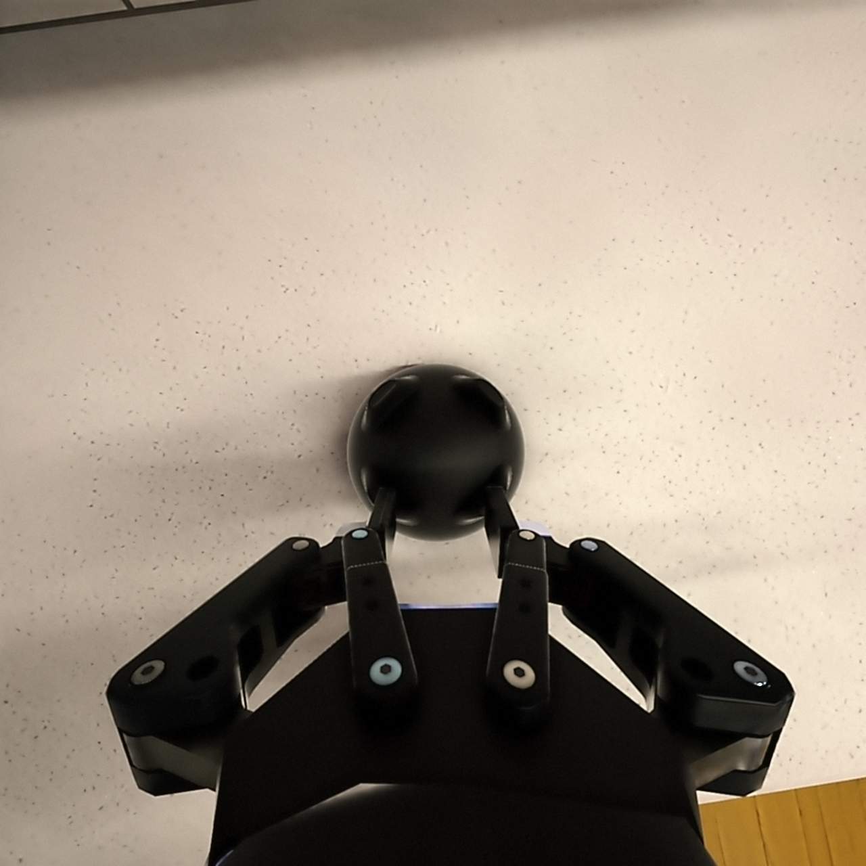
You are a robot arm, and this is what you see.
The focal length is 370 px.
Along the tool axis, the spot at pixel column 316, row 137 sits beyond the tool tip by 180mm.
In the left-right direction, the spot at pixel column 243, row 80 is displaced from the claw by 151mm left.
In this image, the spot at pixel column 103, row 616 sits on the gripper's left.
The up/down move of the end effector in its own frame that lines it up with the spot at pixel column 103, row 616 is 109mm down.
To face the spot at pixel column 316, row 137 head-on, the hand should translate 93mm left and 218mm up.
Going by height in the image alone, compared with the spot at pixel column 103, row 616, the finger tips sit higher.
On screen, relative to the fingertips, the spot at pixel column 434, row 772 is lower.
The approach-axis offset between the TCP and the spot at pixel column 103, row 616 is 49mm.
